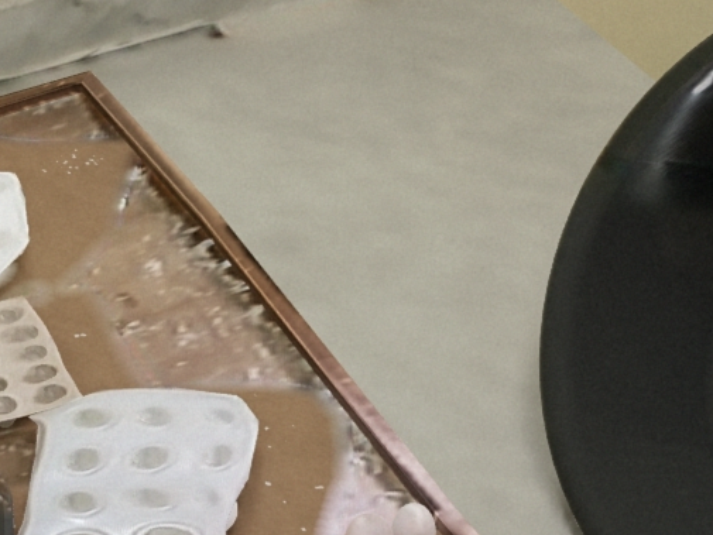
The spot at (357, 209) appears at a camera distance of 3.4 meters.
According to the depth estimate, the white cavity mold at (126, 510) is 2.2 meters from the camera.
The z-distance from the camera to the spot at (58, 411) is 2.3 meters.
